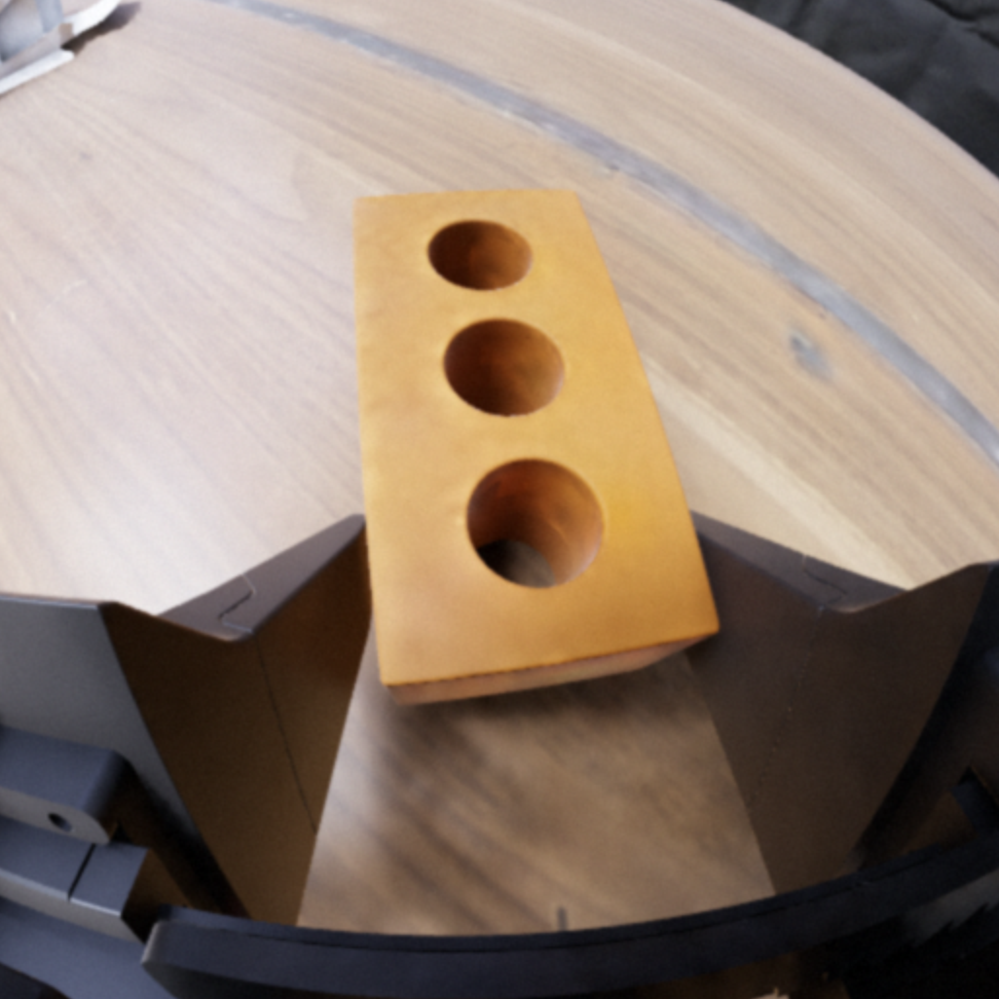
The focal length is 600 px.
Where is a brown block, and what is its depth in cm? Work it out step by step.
Pixel: (509, 295)
Endpoints: (360, 453), (661, 423)
Size in pixels = sqrt((661 - 360)^2 + (453 - 423)^2) = 302 px
Physical size ≈ 4.9 cm
Depth = focal length * physical size / size in pixels = 600 * 4.9 / 302 = 9.7 cm
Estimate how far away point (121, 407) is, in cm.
13.5
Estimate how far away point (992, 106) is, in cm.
26.7
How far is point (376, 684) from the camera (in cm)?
11.2
